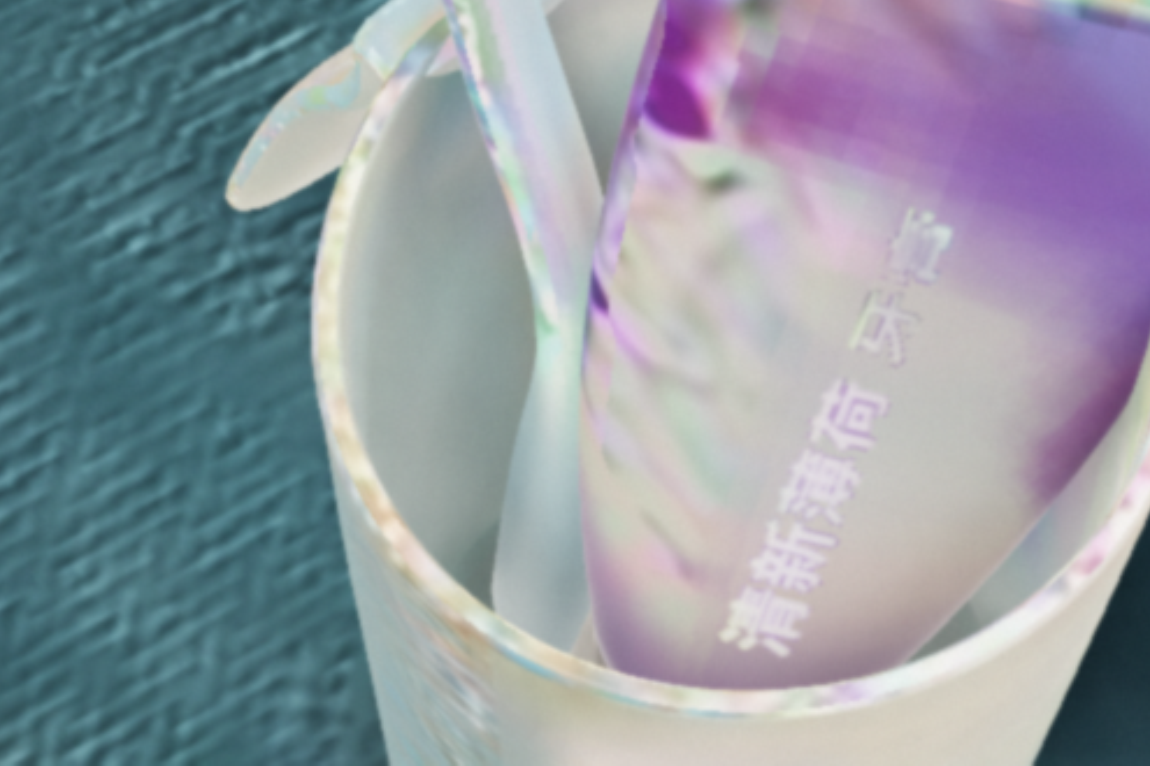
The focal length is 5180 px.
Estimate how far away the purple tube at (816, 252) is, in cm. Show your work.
Actual size ≈ 5.3 cm
Edges: (606, 193), (1147, 347)
Size in pixels = √((1147 − 606)² + (347 − 193)²) = 562 px
Depth = focal length × actual size ÷ size in pixels = 5180 × 5.3 ÷ 562 = 48.9 cm
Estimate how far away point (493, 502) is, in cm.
56.8
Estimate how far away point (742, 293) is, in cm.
48.3
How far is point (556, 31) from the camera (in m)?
0.503
